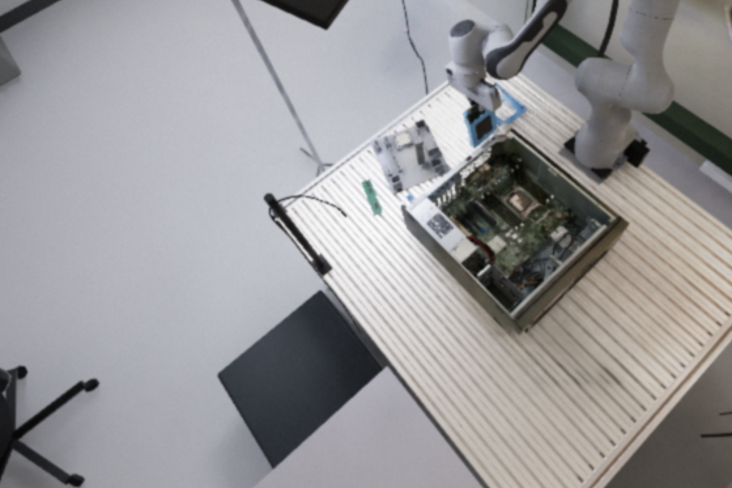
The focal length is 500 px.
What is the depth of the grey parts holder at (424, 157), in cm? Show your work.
True size ≈ 20.7 cm
Edge pixels: (381, 168), (437, 144)
Size in the image = √((437 − 381)² + (168 − 144)²) = 61 px
Depth = focal length × true size ÷ size in the image = 500 × 20.7 ÷ 61 = 169.7 cm
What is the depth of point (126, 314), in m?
2.39
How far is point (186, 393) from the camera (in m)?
2.19
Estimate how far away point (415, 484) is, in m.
1.25
